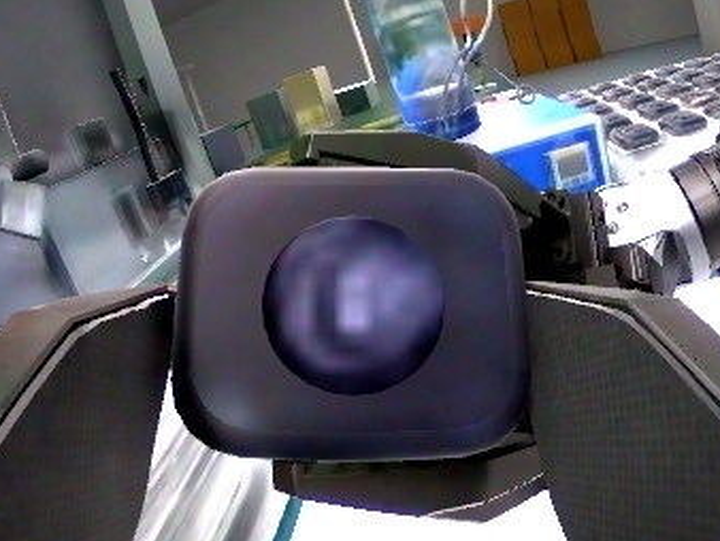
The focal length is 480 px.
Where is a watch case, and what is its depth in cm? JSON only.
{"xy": [329, 316], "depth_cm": 5.7}
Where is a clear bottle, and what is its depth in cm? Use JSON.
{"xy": [418, 28], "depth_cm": 40.4}
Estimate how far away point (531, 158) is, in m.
0.37
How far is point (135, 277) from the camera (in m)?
0.67
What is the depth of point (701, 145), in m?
0.33
